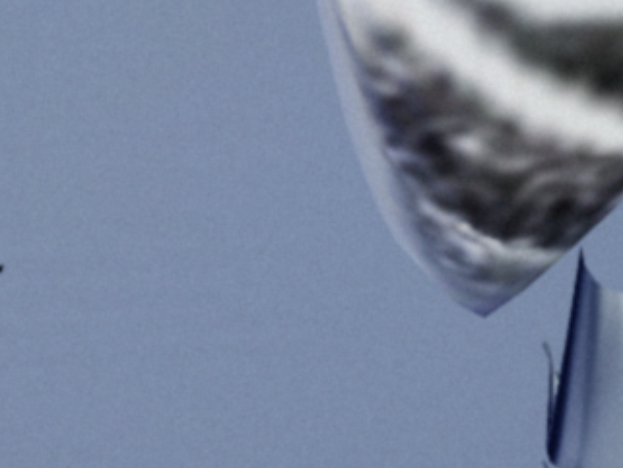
Input: Depth reading at the spot at pixel (x=499, y=292)?
Output: ~0.146 m.
Input: How far away from the viewer does the spot at pixel (x=235, y=317) sit?
Output: ~0.201 m.
Input: whats closer to the camera the spot at pixel (x=614, y=235) or the spot at pixel (x=460, y=288)
Output: The spot at pixel (x=460, y=288).
Input: Which one's further back, the spot at pixel (x=360, y=342) or the spot at pixel (x=96, y=88)?
Output: The spot at pixel (x=360, y=342).
Input: How much is the distance from the spot at pixel (x=499, y=292) to the spot at pixel (x=235, y=317)?
Output: ~0.065 m.
Input: What is the depth value of the spot at pixel (x=431, y=61)?
Output: ~0.116 m.
